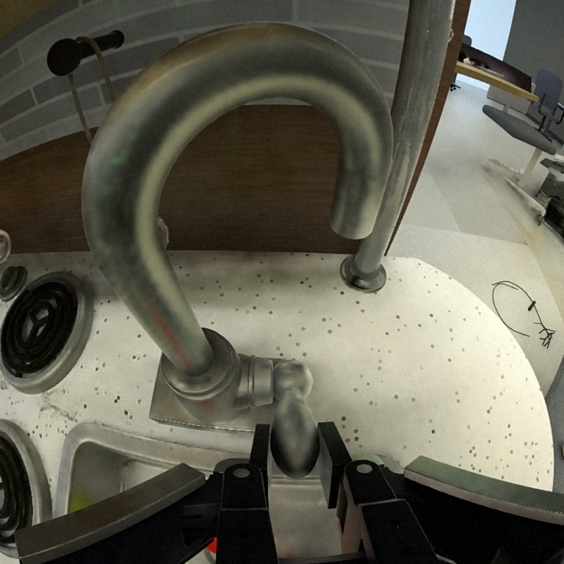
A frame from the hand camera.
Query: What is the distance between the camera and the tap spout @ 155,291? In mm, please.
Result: Maybe 69mm.
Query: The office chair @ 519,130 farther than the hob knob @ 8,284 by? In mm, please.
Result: Approximately 772mm.
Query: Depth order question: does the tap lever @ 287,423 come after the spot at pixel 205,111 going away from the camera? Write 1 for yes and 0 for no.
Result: 1
